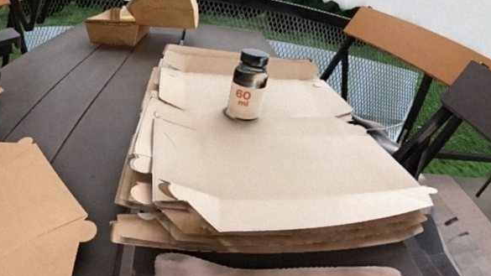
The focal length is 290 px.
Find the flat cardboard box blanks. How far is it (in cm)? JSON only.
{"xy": [200, 162], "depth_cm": 24.1}
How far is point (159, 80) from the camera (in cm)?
36.9
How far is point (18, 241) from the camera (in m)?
0.15
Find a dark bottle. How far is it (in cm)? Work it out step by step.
Location: (242, 110)
Endpoints: (241, 120), (252, 65)
Size in pixels = √((252 - 241)² + (120 - 65)²) = 56 px
Actual size ≈ 6.5 cm
Depth = focal length · actual size / size in pixels = 290 · 6.5 / 56 = 33.7 cm
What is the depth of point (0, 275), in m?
0.12
